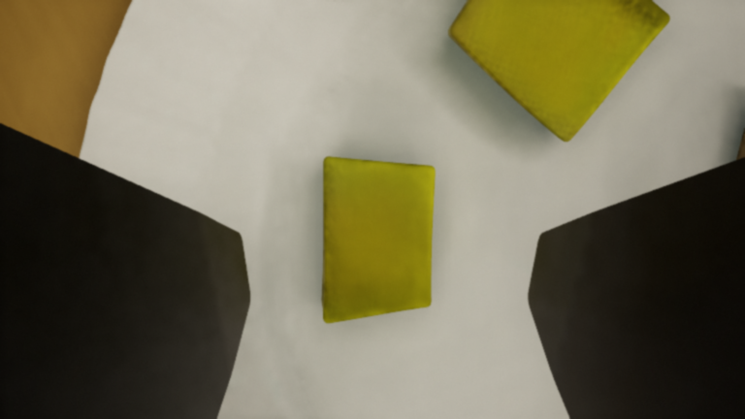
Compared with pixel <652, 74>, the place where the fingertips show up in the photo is lower.
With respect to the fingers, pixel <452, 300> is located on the right.
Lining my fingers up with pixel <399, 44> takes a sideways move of 0.3 cm right.
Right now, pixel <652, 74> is 8.4 cm from the gripper tips.
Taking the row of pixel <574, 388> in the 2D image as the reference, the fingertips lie above it.
